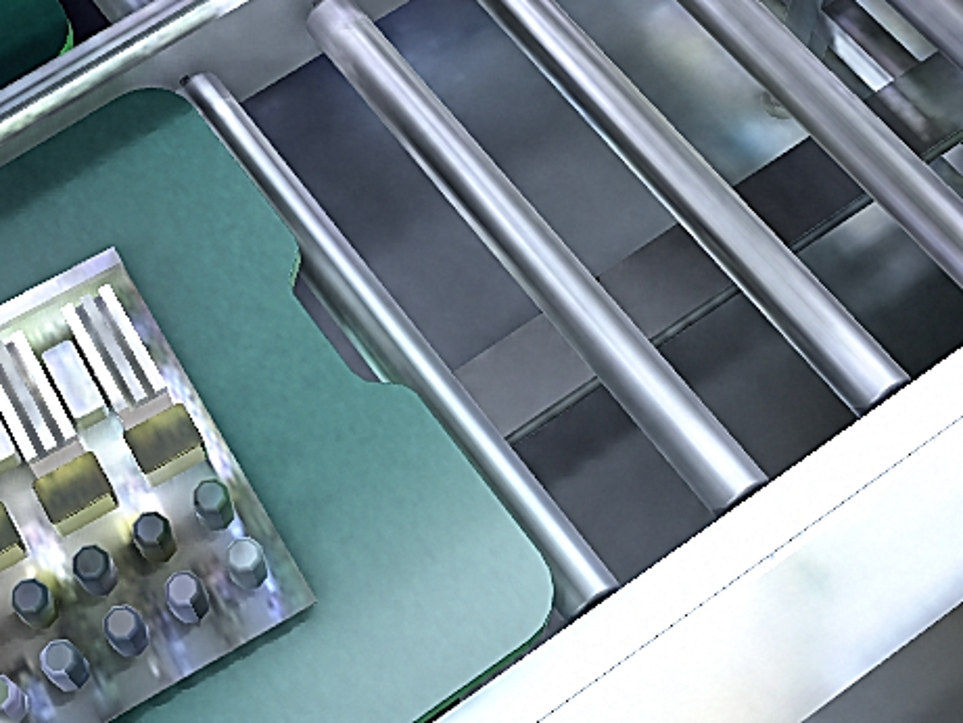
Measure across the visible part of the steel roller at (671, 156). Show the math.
Actual size ≈ 3.9 cm
Edges: (644, 183), (687, 142)
Size in pixels = √((687 − 644)² + (183 − 142)²) = 59 px
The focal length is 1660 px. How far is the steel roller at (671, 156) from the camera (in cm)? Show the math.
Depth = focal length × actual size / size in pixels = 1660 × 3.9 / 59 = 109.7 cm
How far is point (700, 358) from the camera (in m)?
1.817
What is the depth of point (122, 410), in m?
0.963
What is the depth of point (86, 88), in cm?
111.3
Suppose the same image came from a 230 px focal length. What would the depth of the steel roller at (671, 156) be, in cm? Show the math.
Depth = focal length × actual size / size in pixels = 230 × 3.9 / 59 = 15.2 cm
